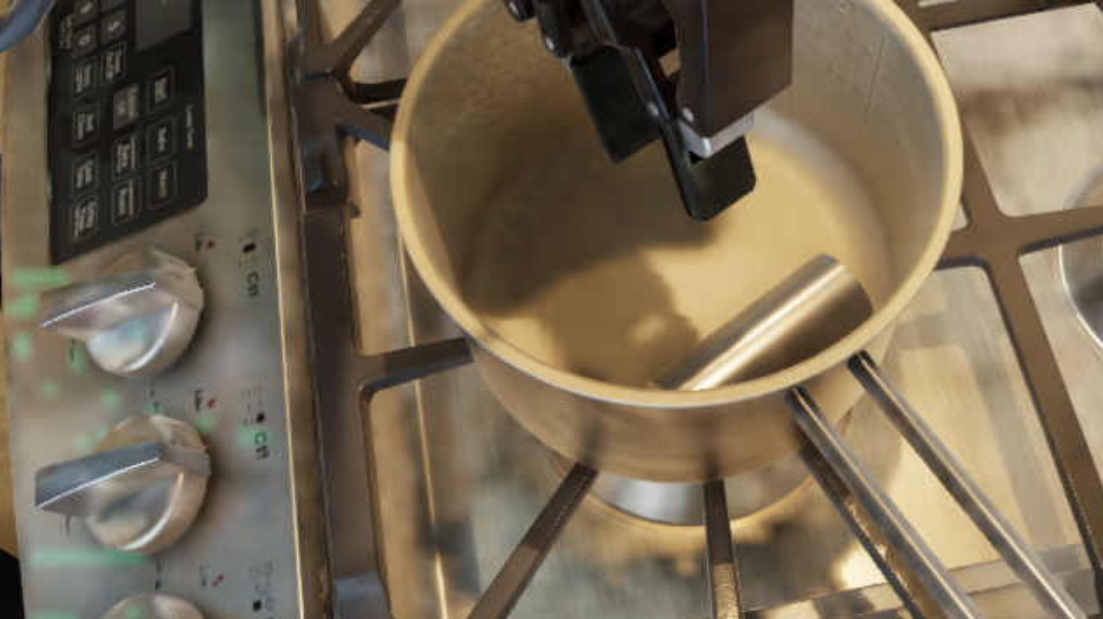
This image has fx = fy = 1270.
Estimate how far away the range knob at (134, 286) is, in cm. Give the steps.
Real size ≈ 5.1 cm
Endpoints: (89, 353), (163, 245)
Size in pixels = √((163 − 89)² + (353 − 245)²) = 131 px
Depth = focal length × real size / size in pixels = 1270 × 5.1 / 131 = 49.4 cm
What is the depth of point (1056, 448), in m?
0.44
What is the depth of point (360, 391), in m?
0.47
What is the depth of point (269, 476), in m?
0.46
